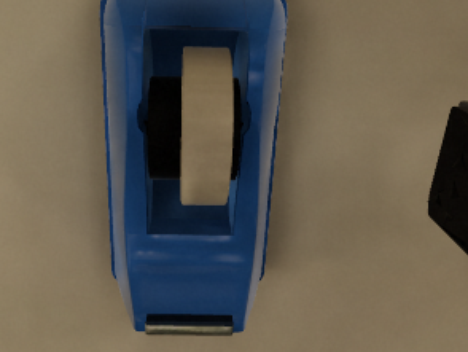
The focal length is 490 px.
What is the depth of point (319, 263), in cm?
18.4
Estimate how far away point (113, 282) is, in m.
0.19
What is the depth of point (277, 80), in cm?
12.6
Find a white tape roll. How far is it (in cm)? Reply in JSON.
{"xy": [210, 176], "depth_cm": 11.3}
